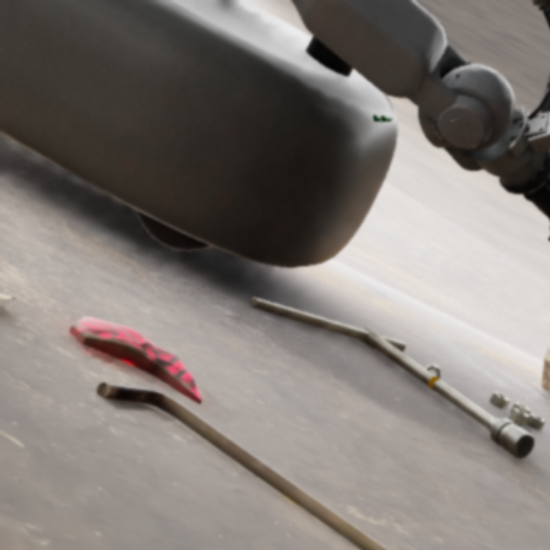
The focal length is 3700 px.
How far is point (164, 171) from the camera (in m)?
4.17
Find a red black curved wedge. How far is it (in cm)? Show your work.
Position in the image: (113, 336)
Endpoints: (78, 321), (195, 380)
Size in pixels = √((195 - 78)² + (380 - 321)²) = 131 px
Physical size ≈ 13.1 cm
Depth = focal length × physical size / size in pixels = 3700 × 13.1 / 131 = 370.0 cm
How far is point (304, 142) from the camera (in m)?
4.21
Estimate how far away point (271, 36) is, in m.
4.33
